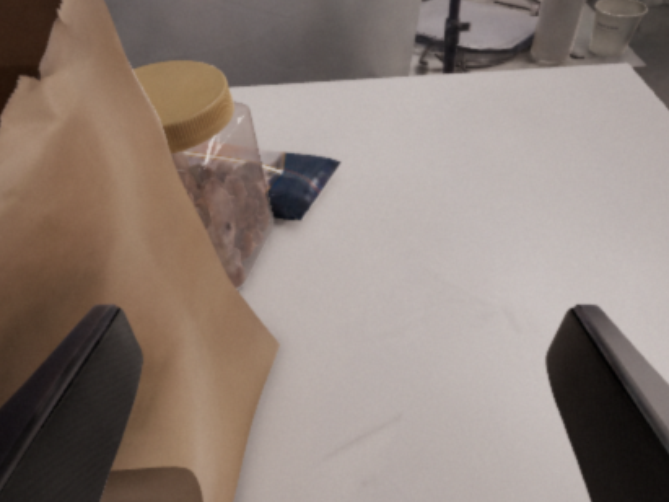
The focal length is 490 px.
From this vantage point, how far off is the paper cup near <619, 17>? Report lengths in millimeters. 864 millimeters.
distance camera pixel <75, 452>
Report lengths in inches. 3.7 inches.
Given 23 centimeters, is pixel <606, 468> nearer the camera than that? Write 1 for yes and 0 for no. 1
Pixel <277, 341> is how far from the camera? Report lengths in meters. 0.366 meters.
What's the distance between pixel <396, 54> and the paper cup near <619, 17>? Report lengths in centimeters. 40.9 centimeters.
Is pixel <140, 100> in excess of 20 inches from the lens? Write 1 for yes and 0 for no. 0
